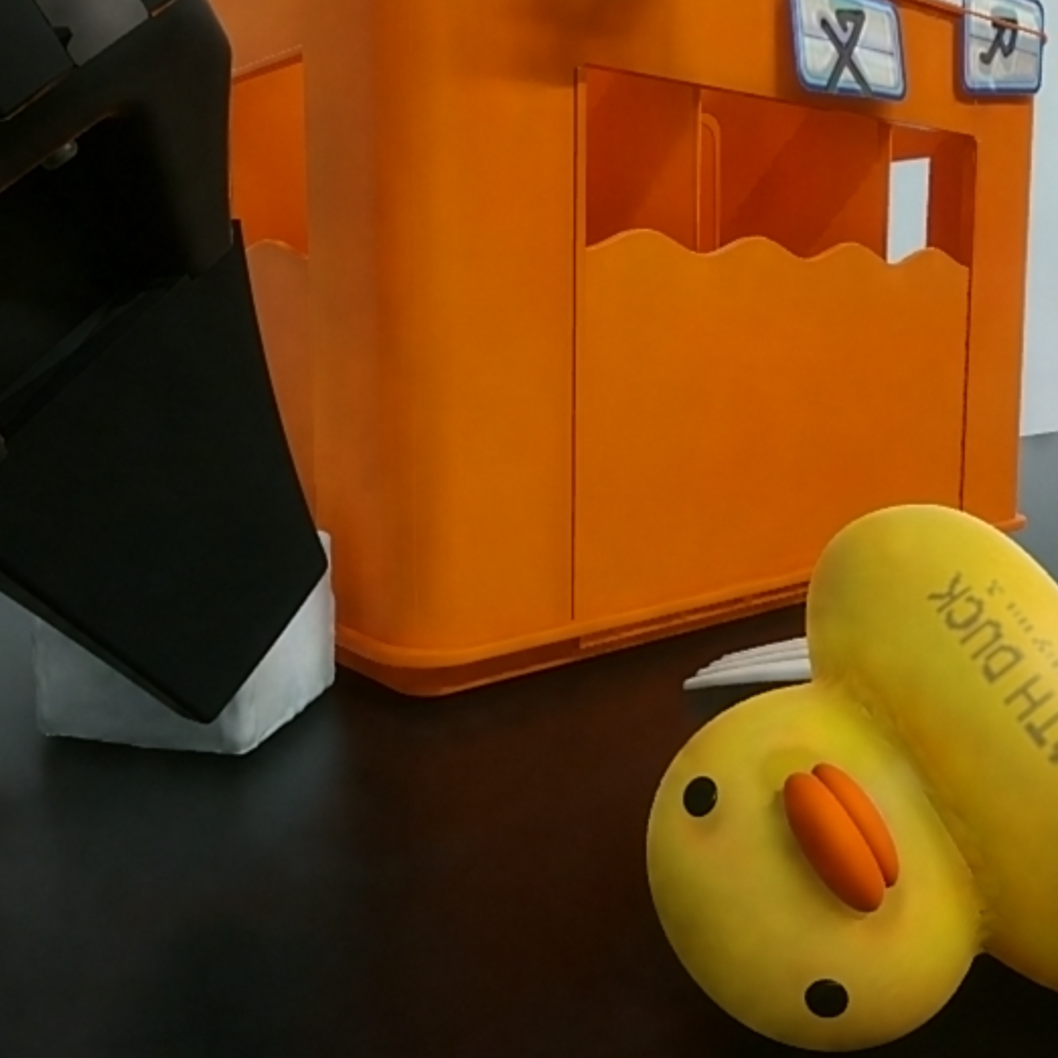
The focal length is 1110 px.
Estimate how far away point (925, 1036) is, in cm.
9.4
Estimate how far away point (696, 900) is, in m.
0.09
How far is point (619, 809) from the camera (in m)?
0.14
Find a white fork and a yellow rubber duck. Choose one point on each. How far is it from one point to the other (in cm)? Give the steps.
White fork: at (791, 661), depth ≈ 16.9 cm
Yellow rubber duck: at (969, 781), depth ≈ 8.2 cm
Offset across the image ≈ 1.3 cm
Depth offset = 16.9 - 8.2 = 8.7 cm
Total distance = √(offset across the image² + depth offset²) = √(1.3² + 8.7²) = 8.8 cm
